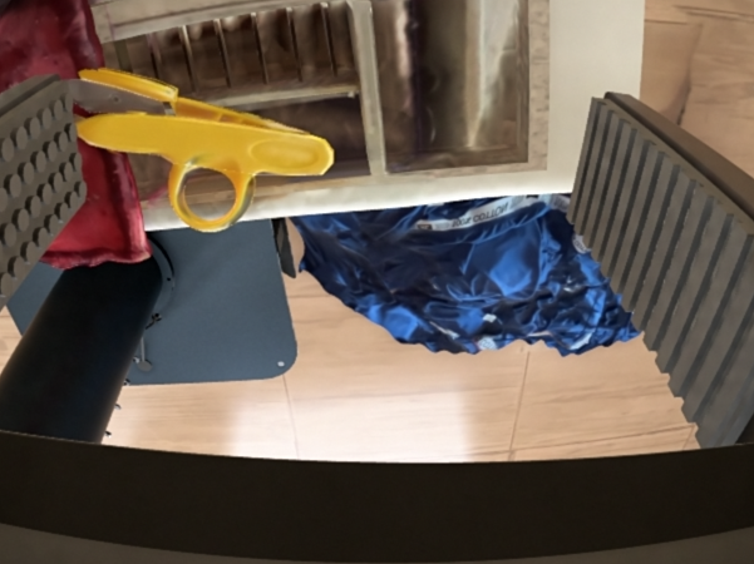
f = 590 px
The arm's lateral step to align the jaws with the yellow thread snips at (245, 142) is 3.6 cm to the left.
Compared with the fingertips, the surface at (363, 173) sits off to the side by 1.1 cm to the right.
